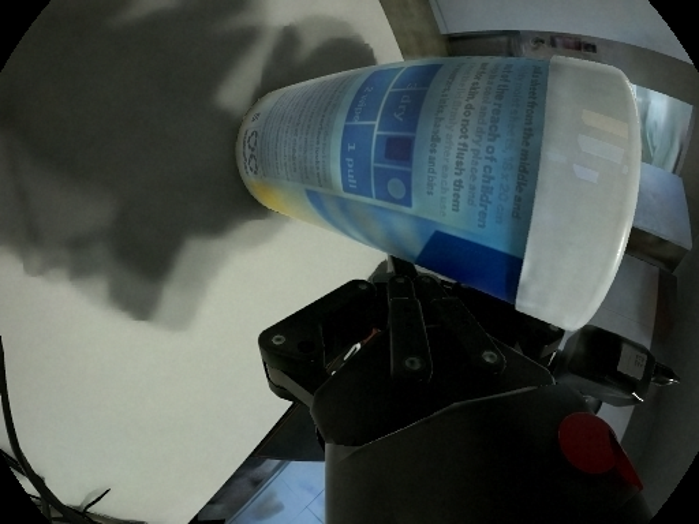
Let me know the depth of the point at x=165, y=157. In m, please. 0.141 m
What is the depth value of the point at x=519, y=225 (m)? 0.063 m
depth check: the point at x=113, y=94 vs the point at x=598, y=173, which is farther the point at x=113, y=94
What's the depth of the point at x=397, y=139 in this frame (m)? 0.083 m
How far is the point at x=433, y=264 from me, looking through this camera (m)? 0.104 m
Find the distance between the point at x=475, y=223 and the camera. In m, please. 0.074 m
